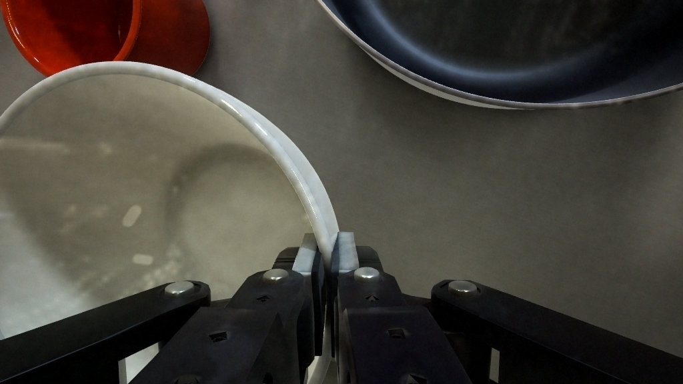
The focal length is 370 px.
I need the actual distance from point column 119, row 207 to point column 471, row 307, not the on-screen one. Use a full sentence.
The Euclidean distance from point column 119, row 207 to point column 471, row 307 measures 0.162 metres.
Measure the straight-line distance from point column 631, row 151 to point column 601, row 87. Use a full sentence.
The real-world distance between point column 631, row 151 and point column 601, row 87 is approximately 0.059 metres.
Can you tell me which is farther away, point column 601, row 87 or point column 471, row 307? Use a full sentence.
Between point column 601, row 87 and point column 471, row 307, the more distant from the lens is point column 601, row 87.
